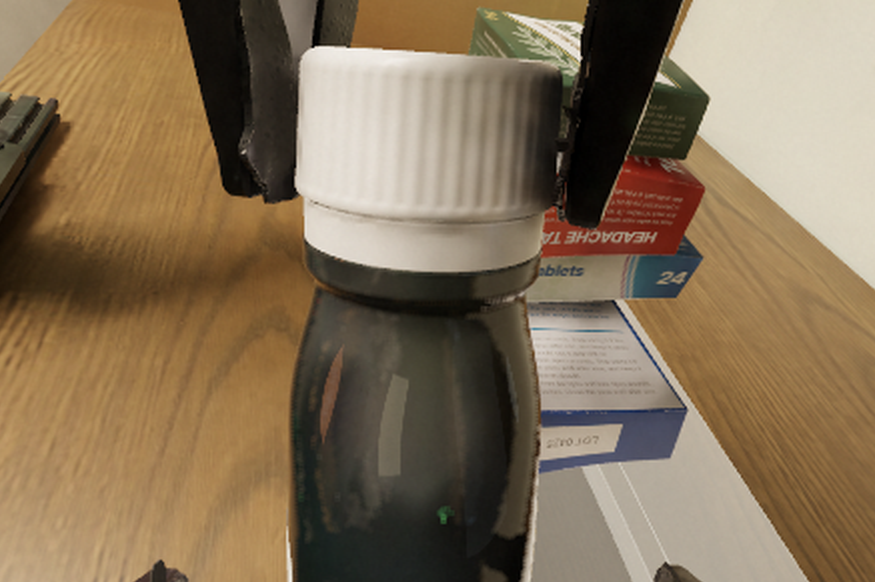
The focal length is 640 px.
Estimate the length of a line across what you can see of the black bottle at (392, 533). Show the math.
Physical size ≈ 2.9 cm
Opposite edges: (286, 532), (534, 536)
Apparent size = √((534 - 286)² + (536 - 532)²) = 248 px
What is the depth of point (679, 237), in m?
0.227
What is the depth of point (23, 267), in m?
0.385
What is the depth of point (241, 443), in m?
0.321
